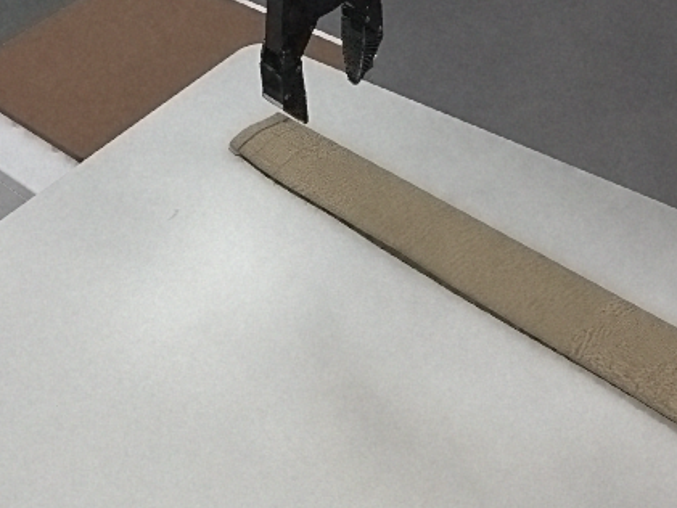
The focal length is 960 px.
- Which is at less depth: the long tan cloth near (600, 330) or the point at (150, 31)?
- The long tan cloth near (600, 330).
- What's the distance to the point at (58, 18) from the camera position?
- 1.76 metres.
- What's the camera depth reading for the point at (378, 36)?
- 0.86 metres.
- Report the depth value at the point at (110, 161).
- 1.00 metres.
